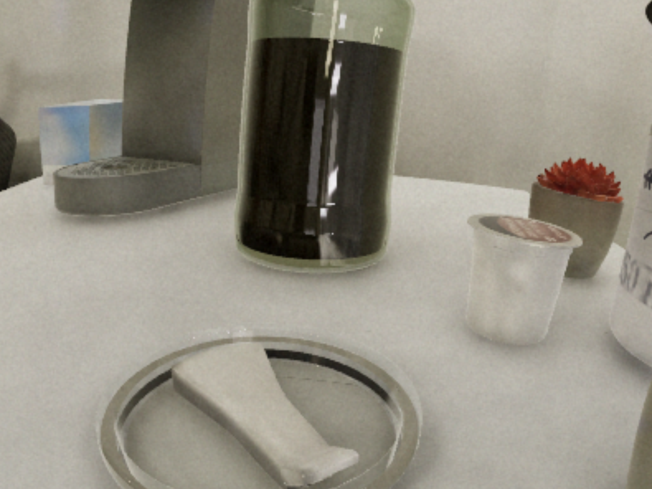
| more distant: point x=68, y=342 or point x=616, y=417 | point x=68, y=342 |
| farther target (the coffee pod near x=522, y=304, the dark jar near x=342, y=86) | dark jar |
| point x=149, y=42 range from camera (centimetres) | 42.4 |
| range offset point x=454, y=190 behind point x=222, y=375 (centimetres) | 41.5 |
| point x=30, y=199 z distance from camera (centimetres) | 43.6 |
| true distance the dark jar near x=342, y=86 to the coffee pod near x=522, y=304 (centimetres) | 13.2 |
